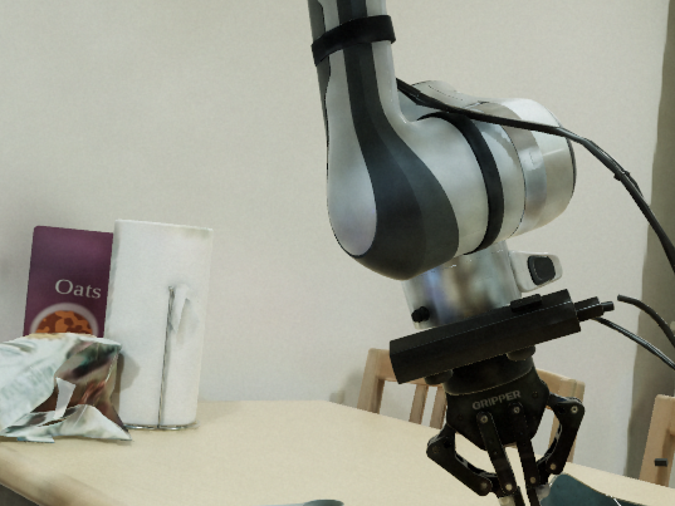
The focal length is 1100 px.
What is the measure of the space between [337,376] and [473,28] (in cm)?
79.3

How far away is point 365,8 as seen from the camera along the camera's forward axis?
0.700 meters

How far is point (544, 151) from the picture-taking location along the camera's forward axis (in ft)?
2.410

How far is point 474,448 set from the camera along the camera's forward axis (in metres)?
1.624

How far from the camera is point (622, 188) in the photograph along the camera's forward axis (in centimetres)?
265.0

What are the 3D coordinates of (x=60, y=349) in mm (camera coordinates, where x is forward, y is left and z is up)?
(1469, 365, -128)

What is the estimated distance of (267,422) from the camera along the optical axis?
1708 mm

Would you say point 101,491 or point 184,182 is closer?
point 101,491

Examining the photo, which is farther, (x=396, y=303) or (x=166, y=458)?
(x=396, y=303)

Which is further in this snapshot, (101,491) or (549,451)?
(101,491)

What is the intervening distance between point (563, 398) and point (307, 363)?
1292 millimetres

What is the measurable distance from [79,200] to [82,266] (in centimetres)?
18.9

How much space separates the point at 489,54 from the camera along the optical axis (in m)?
2.358

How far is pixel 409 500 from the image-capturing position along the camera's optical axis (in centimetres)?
121.9

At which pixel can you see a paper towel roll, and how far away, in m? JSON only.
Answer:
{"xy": [148, 279], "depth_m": 1.536}

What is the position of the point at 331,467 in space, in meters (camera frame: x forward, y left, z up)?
(1.376, 0.008, -0.270)

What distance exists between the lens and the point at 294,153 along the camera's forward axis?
6.786 ft

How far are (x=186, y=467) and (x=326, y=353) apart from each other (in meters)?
0.852
